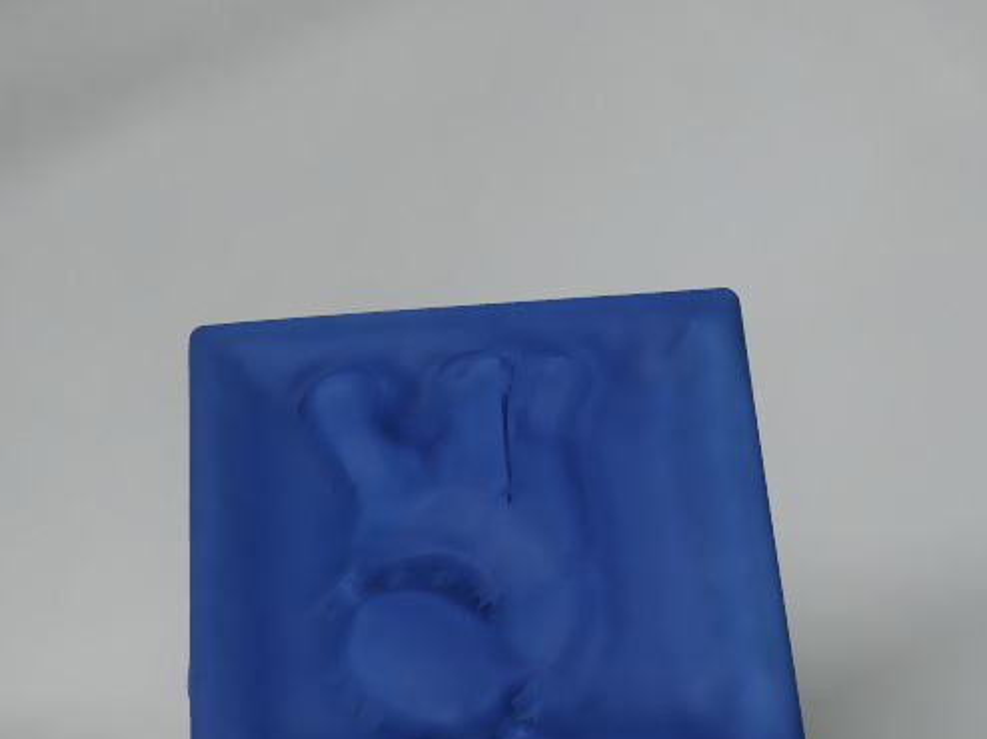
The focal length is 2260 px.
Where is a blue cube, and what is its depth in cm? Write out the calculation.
Location: (500, 662)
Edge pixels: (188, 674), (787, 625)
Apparent size = √((787 - 188)² + (674 - 625)²) = 601 px
Real size ≈ 5.3 cm
Depth = focal length · real size / apparent size = 2260 · 5.3 / 601 = 19.9 cm
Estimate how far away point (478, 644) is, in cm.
20.0
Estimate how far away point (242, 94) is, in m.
0.364
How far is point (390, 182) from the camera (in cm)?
35.6
